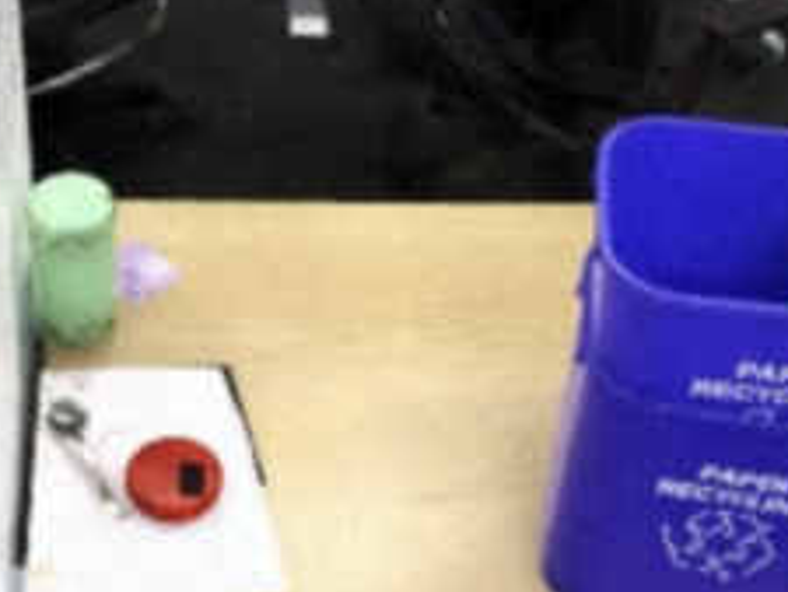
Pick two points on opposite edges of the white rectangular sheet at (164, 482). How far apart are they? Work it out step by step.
Real size ~ 21.9 cm
Endpoints: (32, 501), (262, 468)
Apparent size = sqrt((262 - 32)**2 + (501 - 468)**2) = 232 px
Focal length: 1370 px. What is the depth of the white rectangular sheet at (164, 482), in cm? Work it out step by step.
Depth = focal length * real size / apparent size = 1370 * 21.9 / 232 = 129.3 cm
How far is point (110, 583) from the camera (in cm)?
121.3
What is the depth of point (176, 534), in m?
1.257
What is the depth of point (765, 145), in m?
1.069
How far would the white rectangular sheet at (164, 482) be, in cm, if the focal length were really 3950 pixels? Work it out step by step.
Depth = focal length * real size / apparent size = 3950 * 21.9 / 232 = 372.9 cm
